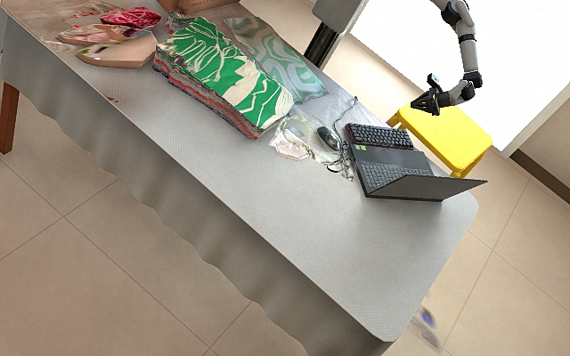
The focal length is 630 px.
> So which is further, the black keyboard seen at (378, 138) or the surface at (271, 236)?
The black keyboard seen at (378, 138).
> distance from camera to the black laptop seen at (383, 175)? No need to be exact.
Around 2.4 m.
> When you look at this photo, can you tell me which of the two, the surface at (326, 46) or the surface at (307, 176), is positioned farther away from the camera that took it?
The surface at (326, 46).
